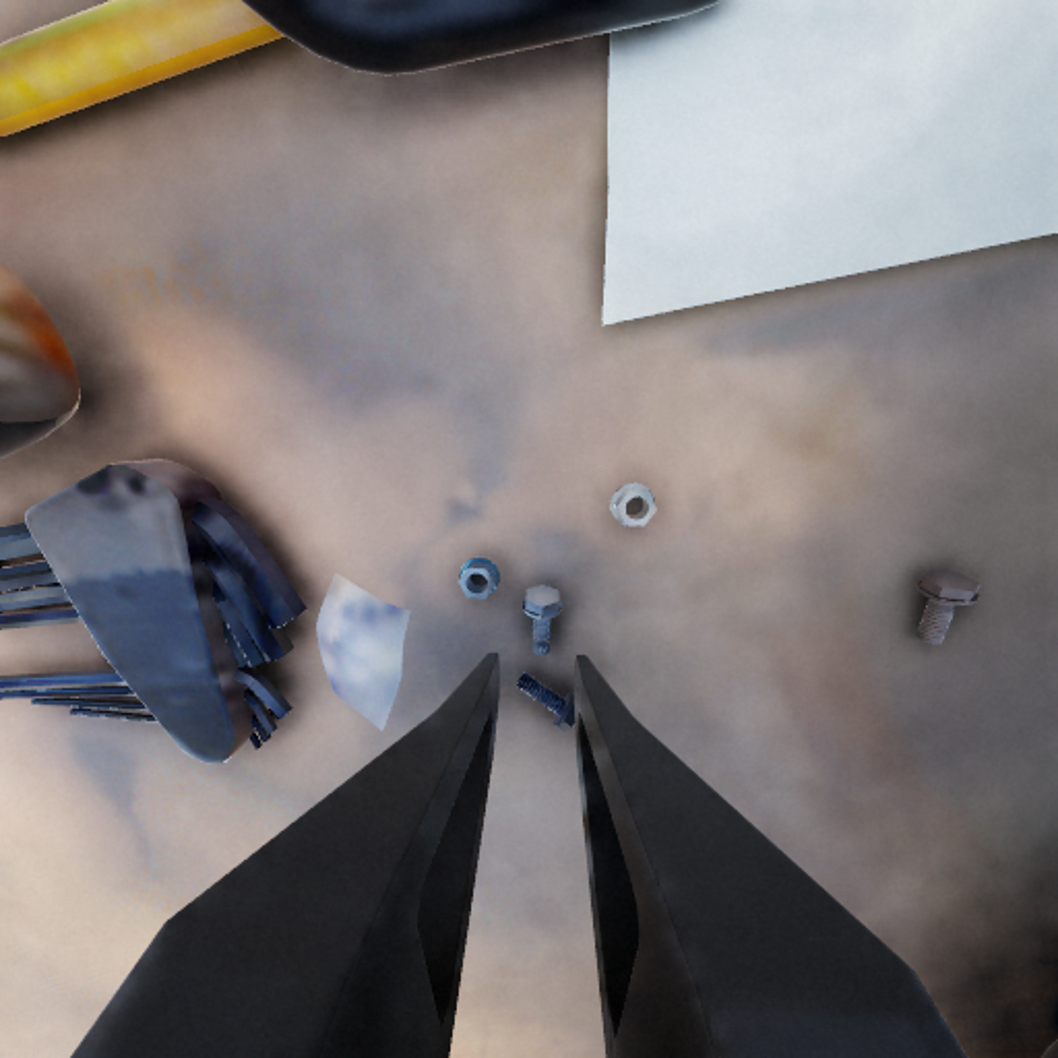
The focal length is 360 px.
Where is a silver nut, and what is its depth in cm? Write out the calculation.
Position in the image: (631, 488)
Endpoints: (611, 505), (655, 505)
Size in pixels = 655 - 611 = 44 px
True size: about 1.2 cm
Depth = focal length * true size / size in pixels = 360 * 1.2 / 44 = 9.8 cm
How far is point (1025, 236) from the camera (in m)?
0.087
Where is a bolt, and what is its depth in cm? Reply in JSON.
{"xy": [542, 610], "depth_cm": 10.6}
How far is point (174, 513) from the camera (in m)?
0.100
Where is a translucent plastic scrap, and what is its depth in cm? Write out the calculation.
Position in the image: (360, 616)
Endpoints: (318, 637), (400, 667)
Size in pixels = sqrt((400 - 318)^2 + (667 - 637)^2) = 87 px
True size: about 2.9 cm
Depth = focal length * true size / size in pixels = 360 * 2.9 / 87 = 12.0 cm
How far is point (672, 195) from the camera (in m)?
0.085
